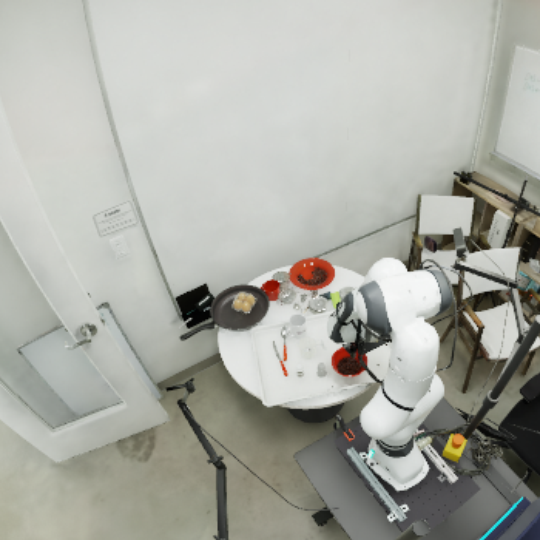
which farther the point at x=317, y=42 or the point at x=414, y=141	The point at x=414, y=141.
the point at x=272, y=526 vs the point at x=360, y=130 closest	The point at x=272, y=526.
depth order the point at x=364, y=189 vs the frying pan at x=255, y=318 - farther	The point at x=364, y=189.
